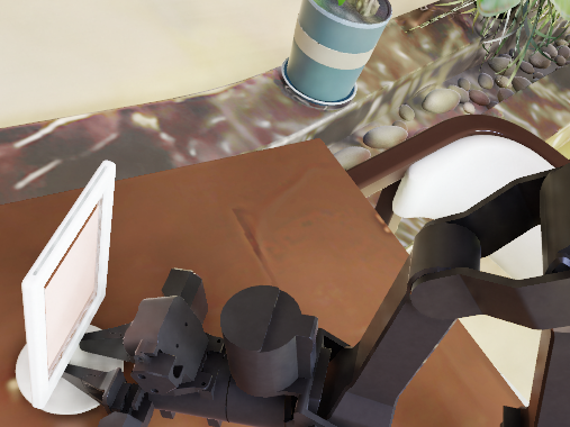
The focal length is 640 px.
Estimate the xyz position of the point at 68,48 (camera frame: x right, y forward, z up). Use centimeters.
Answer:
(-65.9, 199.7, 50.0)

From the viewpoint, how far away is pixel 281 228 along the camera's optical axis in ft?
2.438

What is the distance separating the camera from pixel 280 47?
2.297 m

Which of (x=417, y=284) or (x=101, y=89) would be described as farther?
(x=101, y=89)

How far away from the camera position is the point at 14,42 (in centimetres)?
195.3

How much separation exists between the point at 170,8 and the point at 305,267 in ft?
5.876

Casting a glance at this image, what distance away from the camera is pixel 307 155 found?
83.8cm

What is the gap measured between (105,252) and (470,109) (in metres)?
1.939

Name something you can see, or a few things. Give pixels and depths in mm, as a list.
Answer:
- potted plant (326, 43): 1652 mm
- white sign holder (65, 312): 483 mm

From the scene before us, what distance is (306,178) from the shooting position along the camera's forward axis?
0.810m

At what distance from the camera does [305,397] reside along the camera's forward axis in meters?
0.460

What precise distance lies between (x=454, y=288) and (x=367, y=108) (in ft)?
5.479

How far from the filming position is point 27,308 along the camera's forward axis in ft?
1.300

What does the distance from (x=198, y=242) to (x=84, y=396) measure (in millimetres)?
210

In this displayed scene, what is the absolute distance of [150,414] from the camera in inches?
20.06

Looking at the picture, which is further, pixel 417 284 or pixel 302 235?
pixel 302 235

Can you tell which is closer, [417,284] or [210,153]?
[417,284]

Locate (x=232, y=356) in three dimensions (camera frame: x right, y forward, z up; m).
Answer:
(-0.037, 0.447, -0.100)
